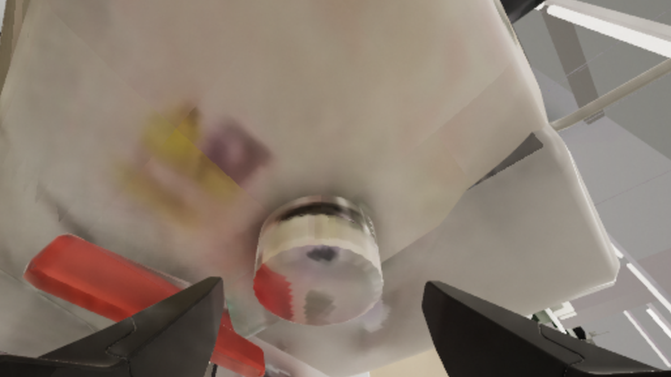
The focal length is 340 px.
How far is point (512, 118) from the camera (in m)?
0.110
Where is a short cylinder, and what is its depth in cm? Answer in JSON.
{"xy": [338, 270], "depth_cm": 10.8}
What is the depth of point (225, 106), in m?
0.103
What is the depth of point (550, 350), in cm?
6.2
